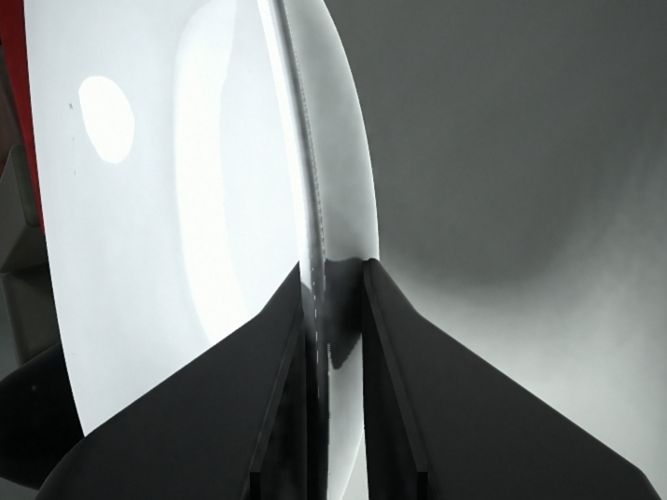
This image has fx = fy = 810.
(1) Camera-wise, pixel (288, 77) or pixel (531, 31), which is closer? Format: JSON
Solution: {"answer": "pixel (288, 77)"}
(2) depth of pixel (493, 462)
Give it in centimeters. Format: JSON
Solution: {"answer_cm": 7.8}
(3) I'd like to know which is nearer the camera: pixel (590, 471) or pixel (120, 268). Format: JSON
Solution: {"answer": "pixel (590, 471)"}
(4) Calculate the distance from pixel (493, 462) to pixel (531, 31). Give it in centimeters. Format: JSON
Solution: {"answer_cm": 18.0}
(5) Find the depth of pixel (414, 459). Give it in centimeters. Format: JSON
Solution: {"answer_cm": 8.0}
(6) Camera distance of pixel (89, 470) (centimeters)? Format: JSON
Solution: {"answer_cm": 7.7}
